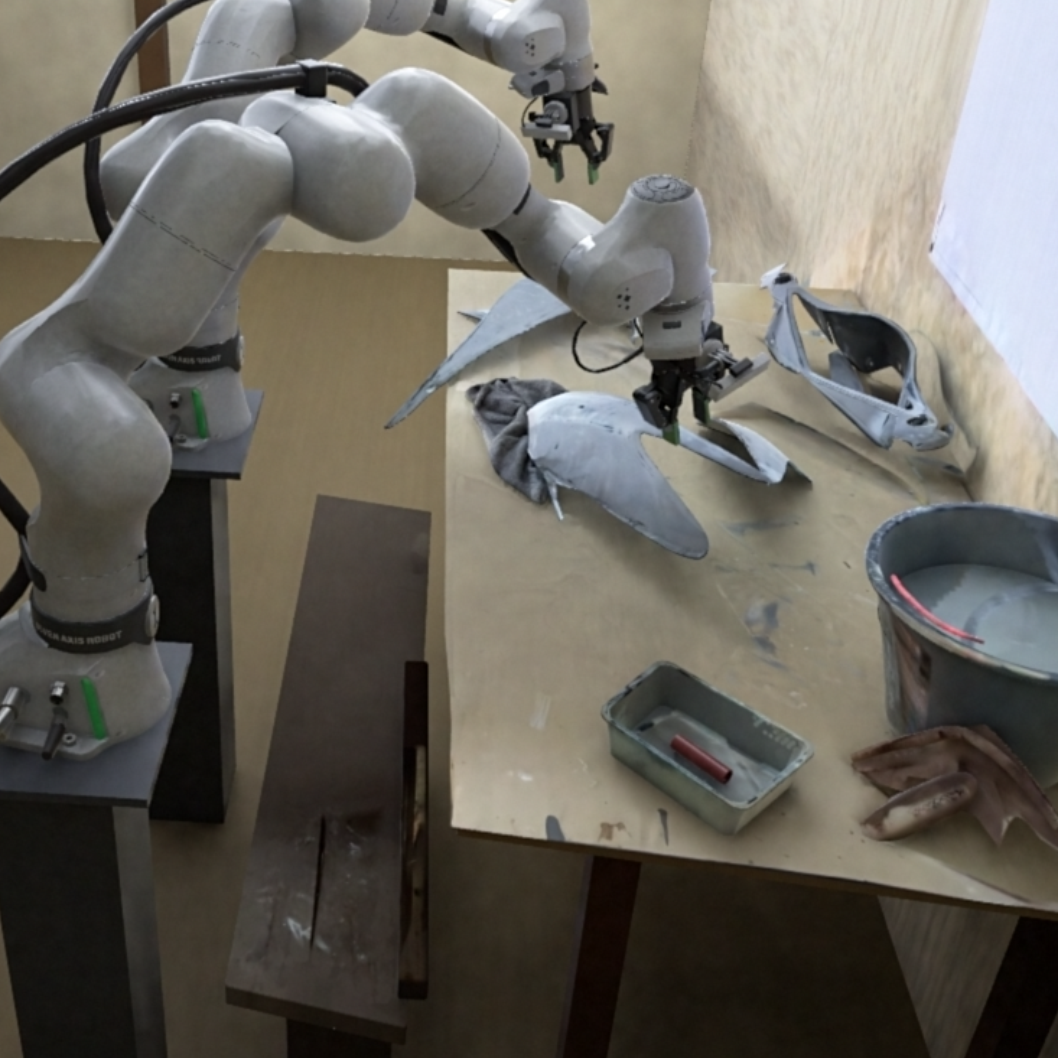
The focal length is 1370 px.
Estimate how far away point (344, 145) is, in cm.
117.3
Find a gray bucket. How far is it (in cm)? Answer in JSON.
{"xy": [1042, 624], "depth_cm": 137.4}
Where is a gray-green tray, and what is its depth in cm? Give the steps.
Pixel: (657, 707)
Opposite edges: (623, 687), (777, 796)
Span in the image = sqrt((777 - 623)**2 + (796 - 687)**2) = 189 px
Real span ~ 18.0 cm
Distance = focal length * real span / span in the image = 1370 * 18.0 / 189 = 130.5 cm
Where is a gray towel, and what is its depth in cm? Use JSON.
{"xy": [491, 407], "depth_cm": 198.5}
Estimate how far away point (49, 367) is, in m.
1.221
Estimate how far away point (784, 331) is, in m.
2.057
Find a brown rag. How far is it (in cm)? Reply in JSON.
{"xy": [957, 768], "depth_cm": 130.5}
